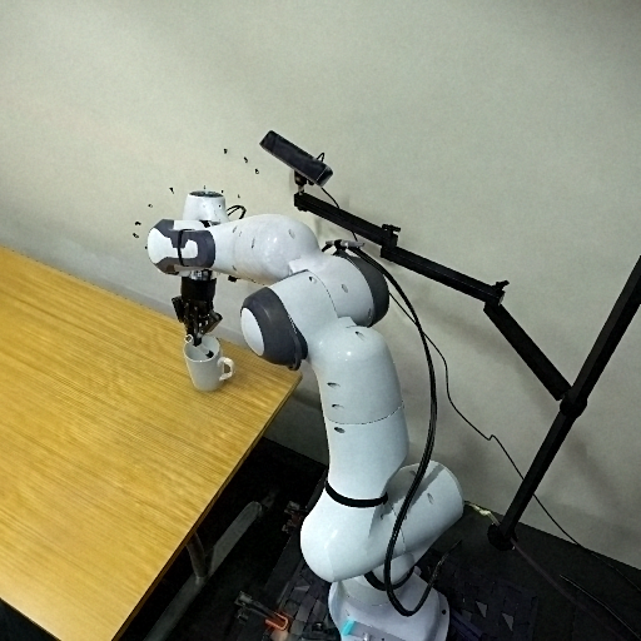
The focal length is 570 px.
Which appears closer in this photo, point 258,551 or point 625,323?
point 625,323

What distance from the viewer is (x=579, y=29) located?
869 millimetres

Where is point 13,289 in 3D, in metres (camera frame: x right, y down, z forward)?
(-0.911, -0.091, 1.692)

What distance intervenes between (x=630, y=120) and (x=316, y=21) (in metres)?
0.571

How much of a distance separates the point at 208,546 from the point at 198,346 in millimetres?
956

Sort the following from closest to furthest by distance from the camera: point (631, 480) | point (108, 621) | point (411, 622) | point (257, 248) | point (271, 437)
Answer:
point (257, 248) < point (411, 622) < point (108, 621) < point (631, 480) < point (271, 437)

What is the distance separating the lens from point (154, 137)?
4.685 ft

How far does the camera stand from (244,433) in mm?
1344

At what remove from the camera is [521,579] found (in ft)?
3.777

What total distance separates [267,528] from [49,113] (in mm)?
1476

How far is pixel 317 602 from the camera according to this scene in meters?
1.102

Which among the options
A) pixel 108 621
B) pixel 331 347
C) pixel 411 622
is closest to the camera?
pixel 331 347

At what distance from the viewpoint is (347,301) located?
769 millimetres

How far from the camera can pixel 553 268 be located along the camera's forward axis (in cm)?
114.3

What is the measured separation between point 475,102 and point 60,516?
1.157 metres

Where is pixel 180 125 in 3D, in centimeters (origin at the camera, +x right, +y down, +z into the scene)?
(-33.3, -46.5, 136.4)

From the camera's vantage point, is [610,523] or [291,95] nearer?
[291,95]

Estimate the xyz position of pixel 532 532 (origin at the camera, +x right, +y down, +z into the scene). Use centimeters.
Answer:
(45.4, 45.4, 122.1)

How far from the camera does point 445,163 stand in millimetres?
1109

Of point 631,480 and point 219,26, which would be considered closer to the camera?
point 219,26

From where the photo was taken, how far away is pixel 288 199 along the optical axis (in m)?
1.353

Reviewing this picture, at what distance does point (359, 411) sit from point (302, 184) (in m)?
0.591

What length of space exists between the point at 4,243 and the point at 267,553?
1.488 metres
